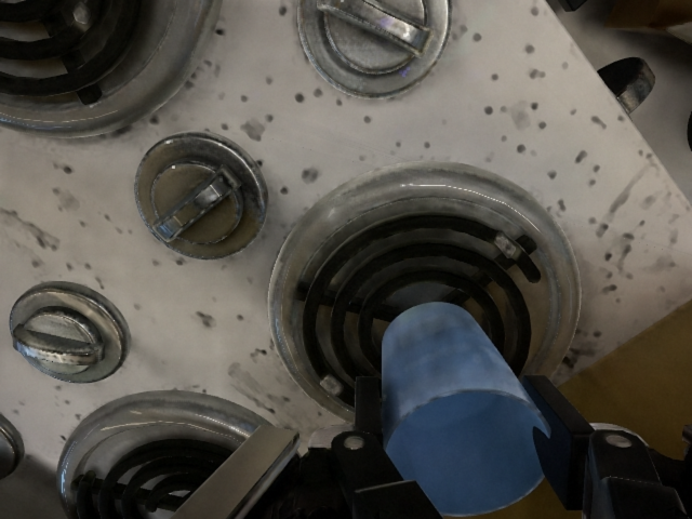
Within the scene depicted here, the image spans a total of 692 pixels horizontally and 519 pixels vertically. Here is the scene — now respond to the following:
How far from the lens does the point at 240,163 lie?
0.634 feet

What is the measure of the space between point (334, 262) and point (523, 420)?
8.7 cm

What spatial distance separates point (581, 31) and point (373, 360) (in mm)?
662

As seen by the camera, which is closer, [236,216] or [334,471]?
[334,471]

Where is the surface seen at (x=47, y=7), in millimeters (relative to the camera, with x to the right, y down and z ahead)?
(-96, -81, 161)

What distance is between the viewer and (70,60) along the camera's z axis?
0.172 meters

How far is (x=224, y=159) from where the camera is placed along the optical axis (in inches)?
7.59

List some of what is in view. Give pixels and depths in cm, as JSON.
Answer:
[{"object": "stove knob", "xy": [60, 346], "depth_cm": 21.8}, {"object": "blue cup", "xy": [480, 410], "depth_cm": 17.8}]

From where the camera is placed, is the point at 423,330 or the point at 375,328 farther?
the point at 375,328

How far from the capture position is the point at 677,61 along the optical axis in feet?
2.282

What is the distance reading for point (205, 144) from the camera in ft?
0.626

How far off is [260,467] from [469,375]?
0.063 metres

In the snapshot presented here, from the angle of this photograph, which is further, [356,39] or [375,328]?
[375,328]

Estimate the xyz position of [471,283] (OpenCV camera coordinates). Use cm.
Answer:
(5.0, 1.0, 19.9)

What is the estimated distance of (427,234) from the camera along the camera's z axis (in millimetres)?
203

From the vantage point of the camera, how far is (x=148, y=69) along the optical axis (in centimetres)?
17.4

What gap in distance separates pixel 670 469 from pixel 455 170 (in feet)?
0.383

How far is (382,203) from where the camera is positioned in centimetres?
19.2
